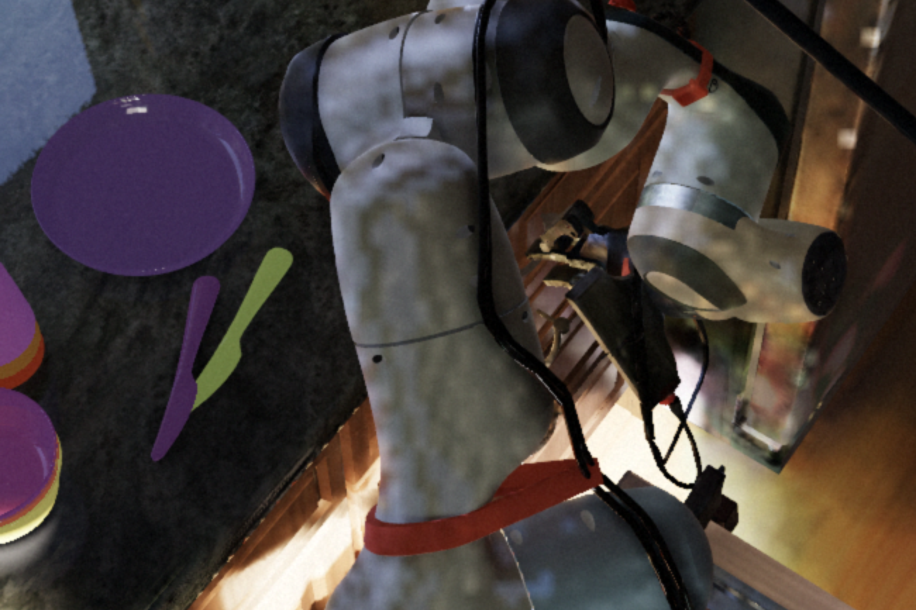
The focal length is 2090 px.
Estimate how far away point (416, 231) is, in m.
1.226
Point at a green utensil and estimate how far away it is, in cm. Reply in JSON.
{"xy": [226, 352], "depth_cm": 172.3}
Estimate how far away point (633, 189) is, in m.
2.194
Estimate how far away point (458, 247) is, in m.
1.235
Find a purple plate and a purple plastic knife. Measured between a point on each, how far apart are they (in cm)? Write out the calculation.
Purple plate: pixel (86, 192), depth ≈ 179.0 cm
Purple plastic knife: pixel (203, 303), depth ≈ 173.6 cm
Gap across the image ≈ 15.0 cm
Depth gap = 179.0 − 173.6 = 5.4 cm
Straight-line distance = √(gap across the image² + depth gap²) = √(15.0² + 5.4²) = 15.9 cm
